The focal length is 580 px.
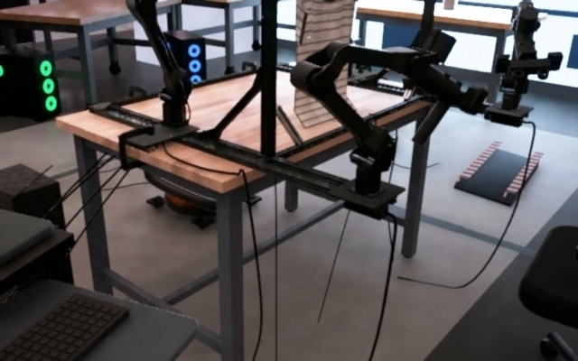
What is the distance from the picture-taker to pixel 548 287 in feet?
4.798

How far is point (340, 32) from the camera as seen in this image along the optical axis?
1915mm

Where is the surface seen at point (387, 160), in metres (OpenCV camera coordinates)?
(0.221, -0.045, 1.292)

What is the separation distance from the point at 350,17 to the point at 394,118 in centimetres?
38.4

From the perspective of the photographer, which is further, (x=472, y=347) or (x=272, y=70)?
(x=472, y=347)

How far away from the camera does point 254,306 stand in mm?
2220

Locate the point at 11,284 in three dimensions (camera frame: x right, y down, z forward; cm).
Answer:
(-54.8, 20.6, 114.1)

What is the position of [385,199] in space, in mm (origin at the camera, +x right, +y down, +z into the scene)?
(218, 42, 1310)

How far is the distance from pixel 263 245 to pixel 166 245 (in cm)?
56.7

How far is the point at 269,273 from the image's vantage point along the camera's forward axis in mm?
2432

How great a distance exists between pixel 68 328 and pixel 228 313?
594mm

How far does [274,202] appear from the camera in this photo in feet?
10.065

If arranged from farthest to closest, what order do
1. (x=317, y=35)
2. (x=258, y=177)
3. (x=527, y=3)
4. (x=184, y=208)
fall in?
1. (x=184, y=208)
2. (x=527, y=3)
3. (x=317, y=35)
4. (x=258, y=177)

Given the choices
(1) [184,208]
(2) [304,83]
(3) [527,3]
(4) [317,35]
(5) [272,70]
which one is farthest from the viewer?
(1) [184,208]

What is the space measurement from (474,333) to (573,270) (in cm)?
64.8

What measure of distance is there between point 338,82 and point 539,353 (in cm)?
117.1

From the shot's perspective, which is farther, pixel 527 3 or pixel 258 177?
pixel 527 3

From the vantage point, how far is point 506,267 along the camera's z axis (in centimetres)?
251.9

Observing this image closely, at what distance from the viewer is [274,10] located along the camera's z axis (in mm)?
1395

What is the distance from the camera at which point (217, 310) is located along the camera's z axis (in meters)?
2.194

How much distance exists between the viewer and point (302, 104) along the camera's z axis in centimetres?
186.4

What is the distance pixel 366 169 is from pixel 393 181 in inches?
82.76

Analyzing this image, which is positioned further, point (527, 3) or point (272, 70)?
point (527, 3)
